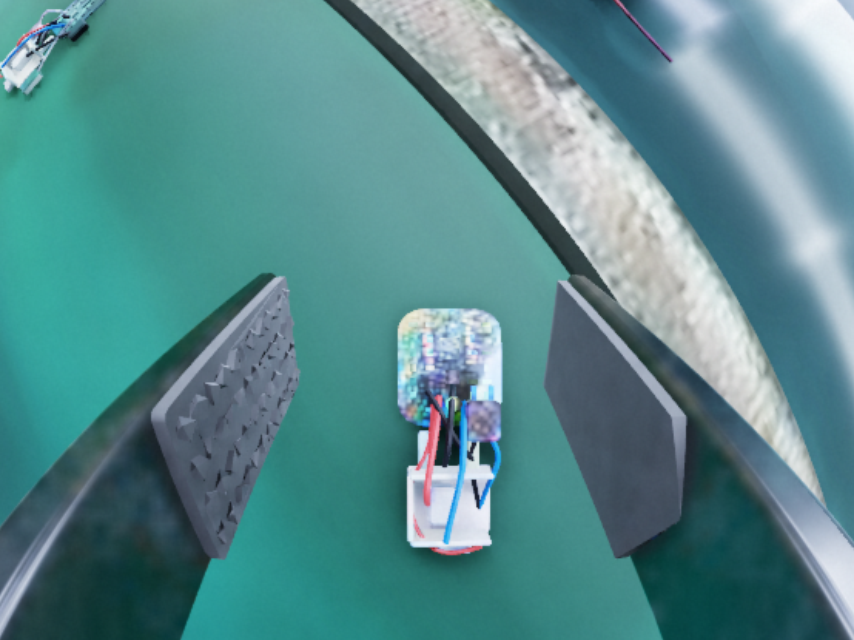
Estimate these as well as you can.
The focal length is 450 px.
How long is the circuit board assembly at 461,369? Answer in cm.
About 9.0 centimeters.
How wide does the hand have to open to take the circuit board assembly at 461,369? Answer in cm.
About 2.8 centimeters.
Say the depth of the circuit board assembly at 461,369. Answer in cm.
About 15.8 centimeters.
